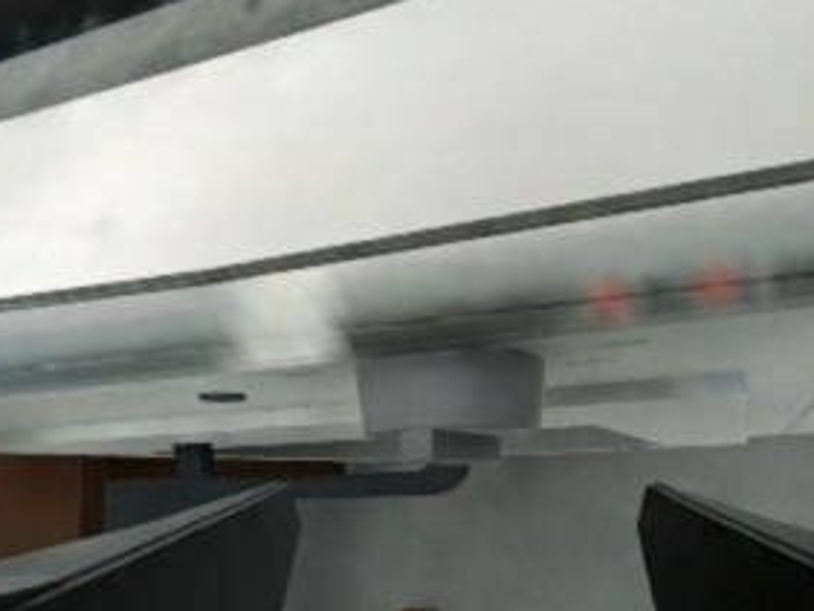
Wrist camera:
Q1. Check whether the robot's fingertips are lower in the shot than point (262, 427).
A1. Yes.

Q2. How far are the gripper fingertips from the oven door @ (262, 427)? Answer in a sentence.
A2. Measured at the fingertips, my distance to the oven door @ (262, 427) is 0.111 m.

